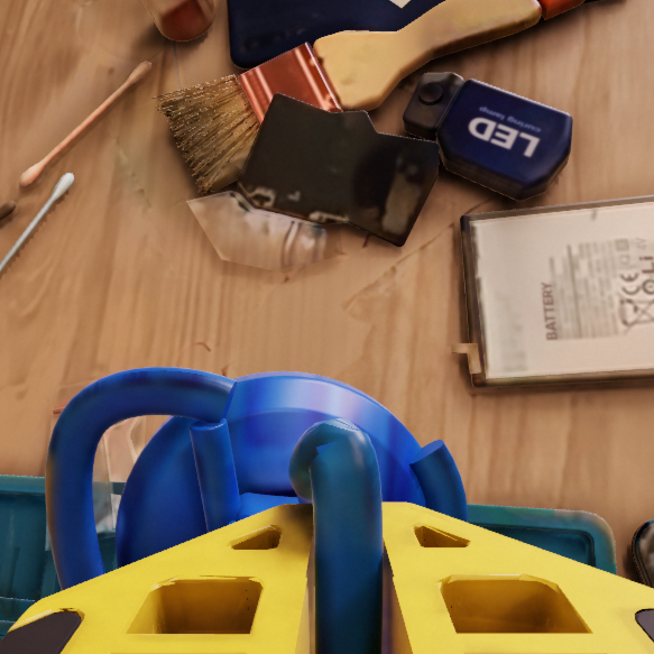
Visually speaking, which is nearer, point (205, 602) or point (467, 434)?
point (205, 602)

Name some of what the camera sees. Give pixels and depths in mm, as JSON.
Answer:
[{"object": "blue suction cup", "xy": [349, 464], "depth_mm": 75}, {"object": "black cover", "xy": [370, 187], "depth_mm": 262}, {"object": "white phone battery", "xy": [555, 327], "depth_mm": 237}, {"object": "small dropper bottle", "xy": [180, 2], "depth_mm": 285}]

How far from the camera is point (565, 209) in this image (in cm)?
24.9

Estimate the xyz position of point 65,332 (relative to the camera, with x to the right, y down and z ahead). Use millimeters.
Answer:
(-98, 2, 271)

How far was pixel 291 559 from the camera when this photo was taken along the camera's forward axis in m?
0.075

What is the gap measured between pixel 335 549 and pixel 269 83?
233 millimetres

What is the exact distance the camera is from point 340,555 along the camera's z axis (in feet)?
0.247

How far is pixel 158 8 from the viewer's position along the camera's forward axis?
0.940 ft

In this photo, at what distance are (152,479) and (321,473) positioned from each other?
0.170ft

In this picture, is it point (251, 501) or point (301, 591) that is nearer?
point (301, 591)

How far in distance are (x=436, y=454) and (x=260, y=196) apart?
16.5 cm

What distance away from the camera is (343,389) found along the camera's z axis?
0.123m

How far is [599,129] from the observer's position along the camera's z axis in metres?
0.262

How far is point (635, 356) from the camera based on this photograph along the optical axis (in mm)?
230

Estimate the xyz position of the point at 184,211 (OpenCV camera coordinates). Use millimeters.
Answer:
(-54, -44, 280)

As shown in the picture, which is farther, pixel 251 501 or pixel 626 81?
pixel 626 81

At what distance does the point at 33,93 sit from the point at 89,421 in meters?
0.248

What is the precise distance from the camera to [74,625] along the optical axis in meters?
0.063
